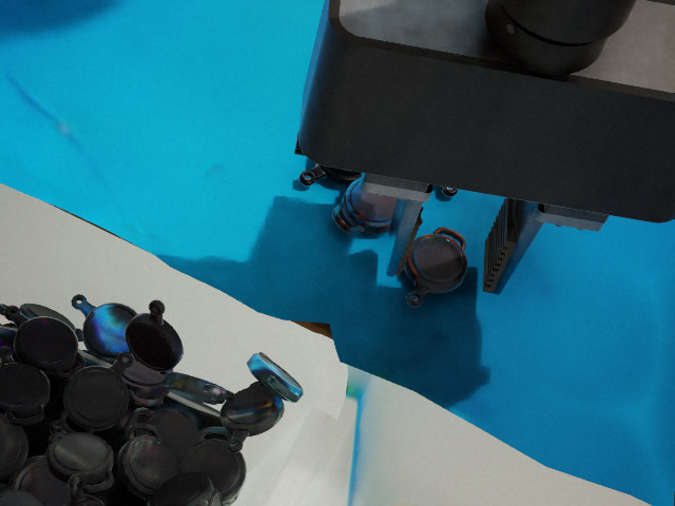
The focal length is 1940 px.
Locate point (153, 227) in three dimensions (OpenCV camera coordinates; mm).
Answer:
(-74, -10, 779)

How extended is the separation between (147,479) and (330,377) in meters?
0.082

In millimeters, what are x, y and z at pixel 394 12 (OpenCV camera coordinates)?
(19, -80, 645)

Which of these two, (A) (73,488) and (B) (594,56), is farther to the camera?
(A) (73,488)

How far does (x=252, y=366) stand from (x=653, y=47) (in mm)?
215

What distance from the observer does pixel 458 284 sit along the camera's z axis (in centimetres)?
78.5

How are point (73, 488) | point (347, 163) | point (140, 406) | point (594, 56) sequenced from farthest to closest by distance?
point (140, 406), point (73, 488), point (347, 163), point (594, 56)

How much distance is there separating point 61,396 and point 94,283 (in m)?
0.055

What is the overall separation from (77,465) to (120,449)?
1.9 centimetres

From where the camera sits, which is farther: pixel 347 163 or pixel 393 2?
pixel 347 163

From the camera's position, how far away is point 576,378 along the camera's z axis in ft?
2.548

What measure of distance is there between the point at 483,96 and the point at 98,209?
195 millimetres

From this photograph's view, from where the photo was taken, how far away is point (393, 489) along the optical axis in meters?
0.834

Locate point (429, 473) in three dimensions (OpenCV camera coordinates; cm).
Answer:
(4.0, 9.5, 83.1)

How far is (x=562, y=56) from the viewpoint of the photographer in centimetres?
63.5

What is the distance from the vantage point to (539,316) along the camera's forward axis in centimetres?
78.9

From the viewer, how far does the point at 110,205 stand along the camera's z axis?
0.781 metres

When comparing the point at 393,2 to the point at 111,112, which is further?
the point at 111,112

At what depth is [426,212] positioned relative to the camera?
807 mm

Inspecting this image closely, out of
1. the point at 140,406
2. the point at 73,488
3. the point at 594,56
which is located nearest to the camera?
the point at 594,56

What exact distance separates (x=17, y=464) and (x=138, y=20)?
202 millimetres

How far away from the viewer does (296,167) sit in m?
0.807

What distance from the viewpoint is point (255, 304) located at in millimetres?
768
